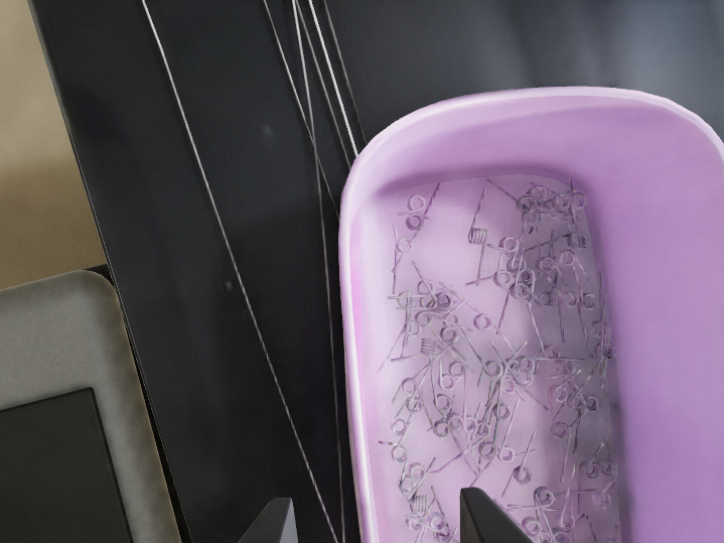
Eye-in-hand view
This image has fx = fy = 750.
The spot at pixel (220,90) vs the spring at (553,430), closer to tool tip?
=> The spring at (553,430)
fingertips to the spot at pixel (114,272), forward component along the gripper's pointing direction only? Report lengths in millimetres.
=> 77 millimetres
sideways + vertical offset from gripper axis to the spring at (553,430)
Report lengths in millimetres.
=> Right 44 millimetres, down 24 millimetres
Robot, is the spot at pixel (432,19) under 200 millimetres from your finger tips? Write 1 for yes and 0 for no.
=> 1
